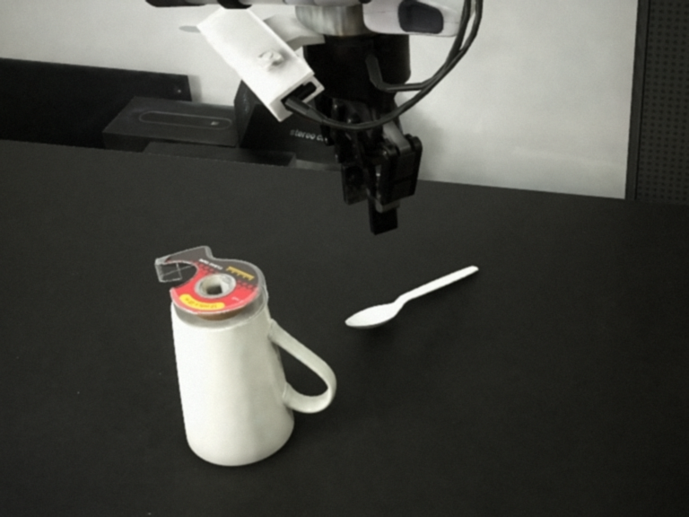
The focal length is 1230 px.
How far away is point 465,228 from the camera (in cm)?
117.1

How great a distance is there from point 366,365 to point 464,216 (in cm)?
23.2

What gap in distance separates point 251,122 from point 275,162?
6.1 centimetres

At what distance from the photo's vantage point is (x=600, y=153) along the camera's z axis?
1.628 meters

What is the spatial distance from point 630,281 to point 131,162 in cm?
54.9

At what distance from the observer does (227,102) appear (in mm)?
1787

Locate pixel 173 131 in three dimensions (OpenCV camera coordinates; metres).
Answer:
(-0.227, -0.169, 1.632)

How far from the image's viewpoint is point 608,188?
1.656 metres

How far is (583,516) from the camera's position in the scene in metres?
0.870

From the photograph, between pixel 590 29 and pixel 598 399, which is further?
pixel 590 29

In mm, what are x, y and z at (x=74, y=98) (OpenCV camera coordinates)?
(-403, -239, 1836)

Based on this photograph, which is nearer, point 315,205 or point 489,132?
point 315,205

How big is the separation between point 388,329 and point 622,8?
0.651 meters

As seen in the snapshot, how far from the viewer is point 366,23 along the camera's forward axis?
2.746 ft

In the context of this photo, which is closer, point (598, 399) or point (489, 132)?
point (598, 399)

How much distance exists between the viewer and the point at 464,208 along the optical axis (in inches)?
47.17

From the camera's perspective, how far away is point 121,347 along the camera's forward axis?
1065 mm
